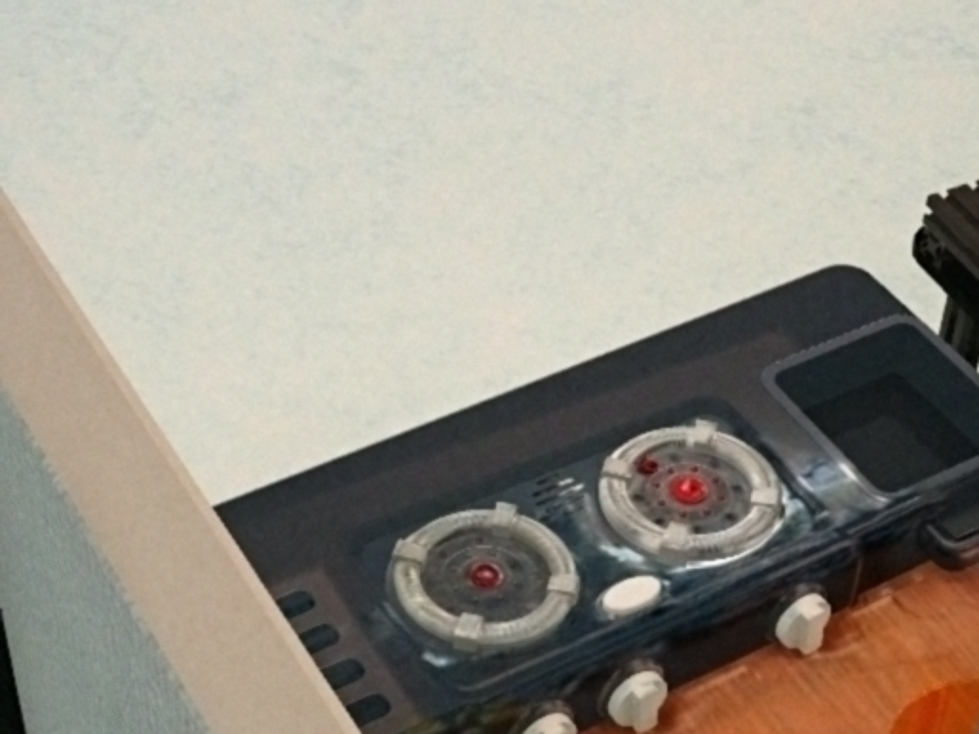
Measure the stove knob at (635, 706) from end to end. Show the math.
Physical size ≈ 2.9 cm
Edge pixels: (618, 724), (663, 679)
Size in pixels = √((663 - 618)² + (724 - 679)²) = 64 px
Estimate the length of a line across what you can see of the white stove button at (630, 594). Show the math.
Physical size ≈ 3.0 cm
Edge pixels: (602, 604), (661, 585)
Size in pixels = √((661 - 602)² + (604 - 585)²) = 62 px
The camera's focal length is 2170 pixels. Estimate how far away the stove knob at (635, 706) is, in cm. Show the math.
Depth = focal length × physical size / size in pixels = 2170 × 2.9 / 64 = 98.3 cm
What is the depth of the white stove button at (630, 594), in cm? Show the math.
Depth = focal length × physical size / size in pixels = 2170 × 3.0 / 62 = 105.0 cm
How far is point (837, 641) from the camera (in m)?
1.038
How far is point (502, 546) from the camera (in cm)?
101.1
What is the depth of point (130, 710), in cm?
83.0
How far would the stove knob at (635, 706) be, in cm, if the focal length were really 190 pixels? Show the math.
Depth = focal length × physical size / size in pixels = 190 × 2.9 / 64 = 8.6 cm
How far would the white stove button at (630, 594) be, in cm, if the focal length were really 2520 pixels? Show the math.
Depth = focal length × physical size / size in pixels = 2520 × 3.0 / 62 = 121.9 cm
